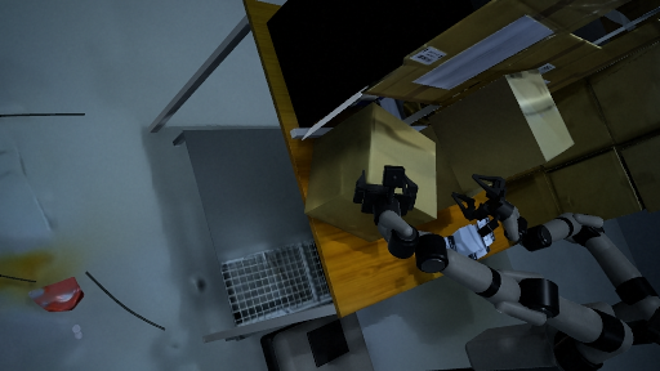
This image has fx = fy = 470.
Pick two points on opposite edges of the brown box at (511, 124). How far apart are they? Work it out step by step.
Physical size ≈ 35.1 cm
Opposite edges: (446, 156), (555, 104)
Size in pixels = √((555 - 446)² + (156 - 104)²) = 121 px
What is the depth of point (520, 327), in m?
1.450
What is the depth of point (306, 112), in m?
1.377
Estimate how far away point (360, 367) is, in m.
2.136
